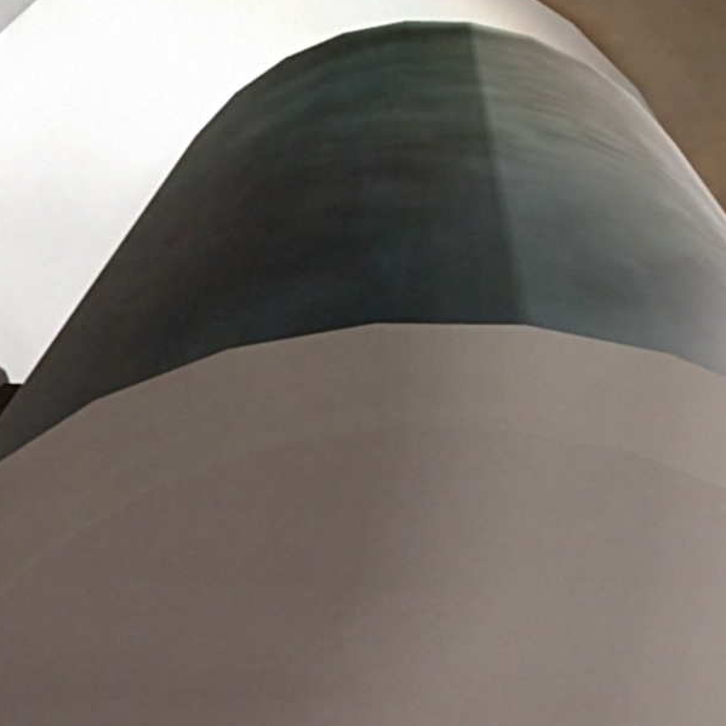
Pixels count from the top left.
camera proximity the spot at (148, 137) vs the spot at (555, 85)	The spot at (555, 85)
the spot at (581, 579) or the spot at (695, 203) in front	The spot at (581, 579)
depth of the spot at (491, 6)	5.5 in
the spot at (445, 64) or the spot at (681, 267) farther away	The spot at (445, 64)
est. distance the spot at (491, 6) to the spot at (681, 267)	4.0 in
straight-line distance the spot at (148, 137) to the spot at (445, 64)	3.2 in
